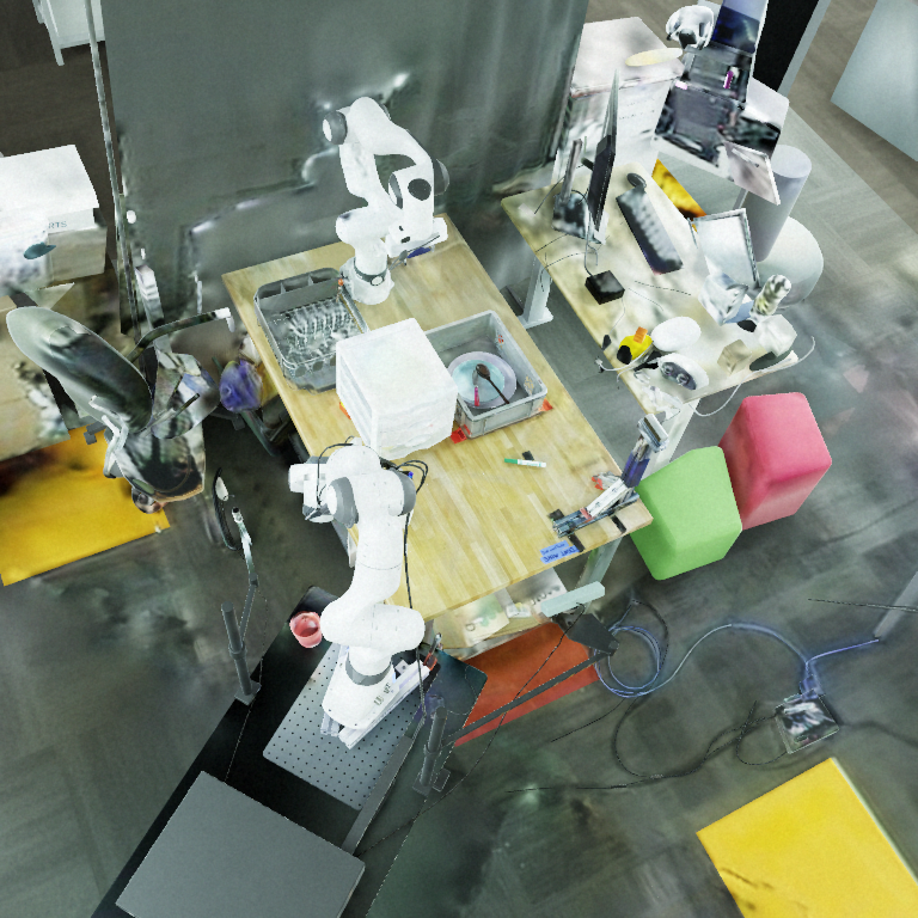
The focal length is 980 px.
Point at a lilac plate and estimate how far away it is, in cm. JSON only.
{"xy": [509, 384], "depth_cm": 340.1}
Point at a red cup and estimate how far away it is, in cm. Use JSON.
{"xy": [306, 634], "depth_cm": 283.0}
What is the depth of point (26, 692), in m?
3.425
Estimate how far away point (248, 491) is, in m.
3.950
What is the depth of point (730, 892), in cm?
328.2
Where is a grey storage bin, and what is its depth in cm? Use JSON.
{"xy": [452, 335], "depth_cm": 341.9}
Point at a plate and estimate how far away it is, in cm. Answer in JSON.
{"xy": [466, 393], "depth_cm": 335.7}
